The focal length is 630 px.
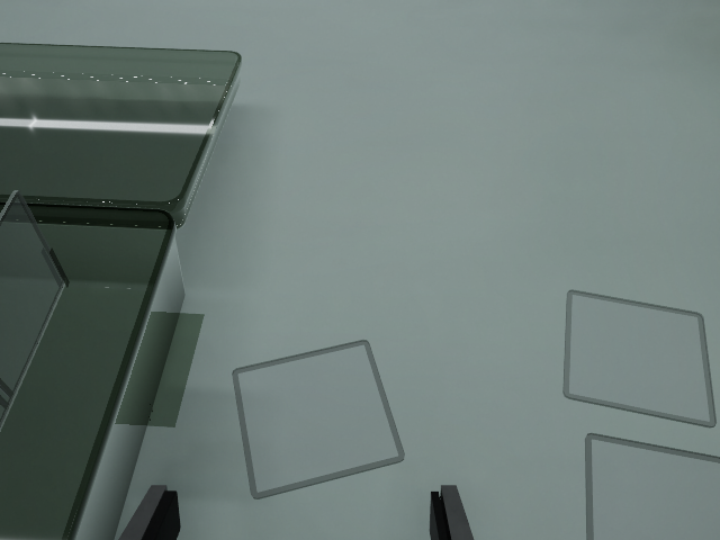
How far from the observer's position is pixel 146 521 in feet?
0.496

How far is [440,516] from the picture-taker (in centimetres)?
15.4

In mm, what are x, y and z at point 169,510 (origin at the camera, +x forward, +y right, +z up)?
(157, -48, -60)

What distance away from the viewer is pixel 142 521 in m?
0.151

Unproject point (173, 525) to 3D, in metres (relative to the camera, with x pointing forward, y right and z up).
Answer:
(0.161, -0.048, -0.066)

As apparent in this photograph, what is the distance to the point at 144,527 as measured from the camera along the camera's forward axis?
0.149 metres

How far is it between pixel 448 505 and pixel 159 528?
2.77 inches

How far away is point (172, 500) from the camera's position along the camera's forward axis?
0.160m

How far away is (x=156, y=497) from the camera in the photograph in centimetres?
16.0

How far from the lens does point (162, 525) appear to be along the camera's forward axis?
15.2 centimetres

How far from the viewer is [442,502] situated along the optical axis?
161 mm

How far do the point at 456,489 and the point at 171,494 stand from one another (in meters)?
0.074

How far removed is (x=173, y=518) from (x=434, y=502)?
0.220ft
